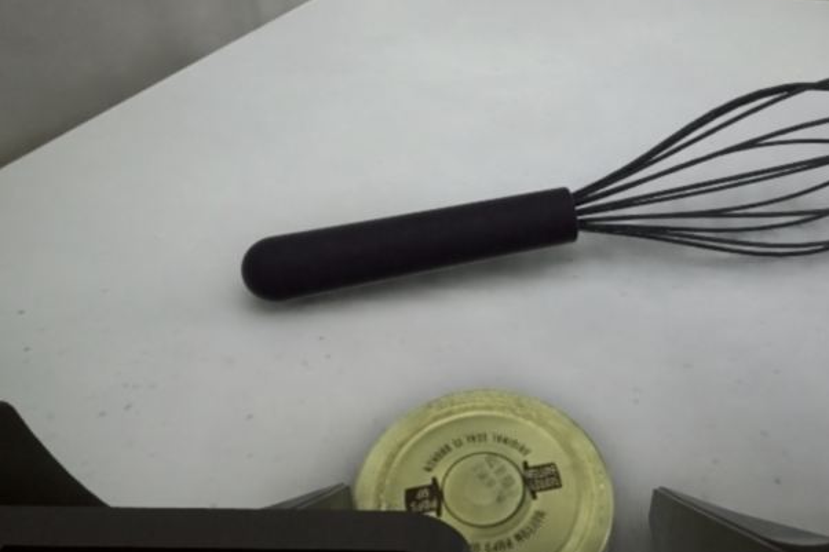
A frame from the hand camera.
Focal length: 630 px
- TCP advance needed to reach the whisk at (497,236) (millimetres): 92
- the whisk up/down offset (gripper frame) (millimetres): 26 up
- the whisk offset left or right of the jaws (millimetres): 2 left
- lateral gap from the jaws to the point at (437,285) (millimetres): 25 left
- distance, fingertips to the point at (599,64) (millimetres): 332
